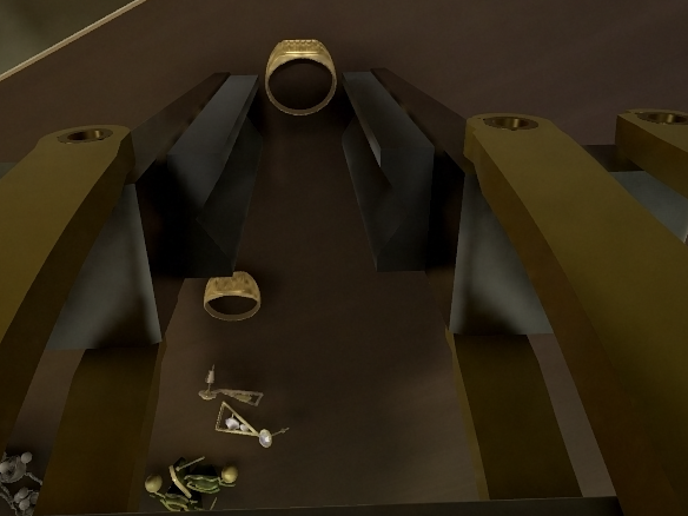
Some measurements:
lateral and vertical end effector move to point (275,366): Left: 0.4 inches, then down: 4.1 inches
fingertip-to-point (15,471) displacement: Left: 4.5 inches, then down: 5.8 inches, then forward: 0.4 inches
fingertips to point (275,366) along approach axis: 0.7 inches
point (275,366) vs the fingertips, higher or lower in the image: Lower
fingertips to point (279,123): 0.4 inches
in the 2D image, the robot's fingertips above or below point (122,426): Above
